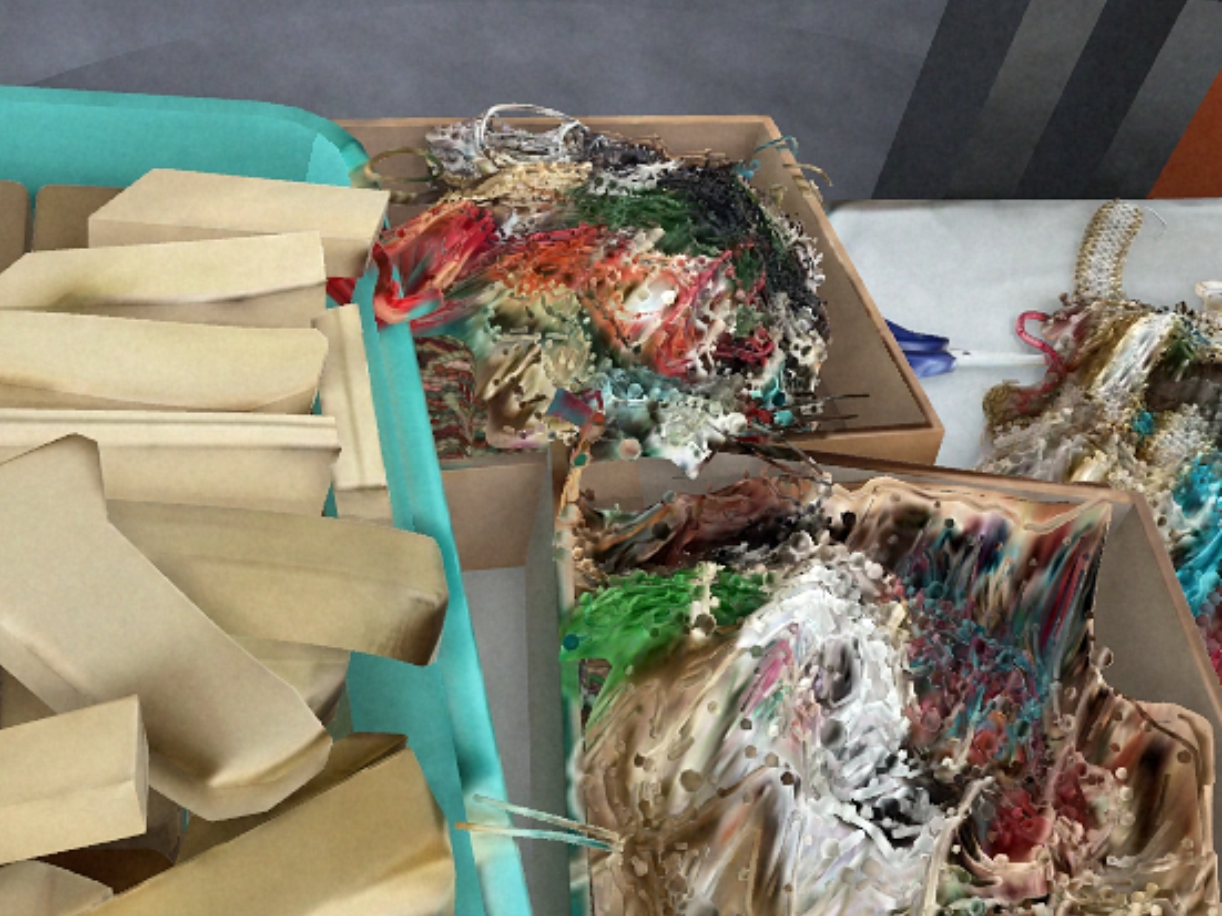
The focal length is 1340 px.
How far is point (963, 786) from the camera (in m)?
0.429
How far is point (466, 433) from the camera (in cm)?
53.3
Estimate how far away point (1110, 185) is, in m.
0.829
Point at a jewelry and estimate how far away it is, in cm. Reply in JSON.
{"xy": [854, 799], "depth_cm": 41.5}
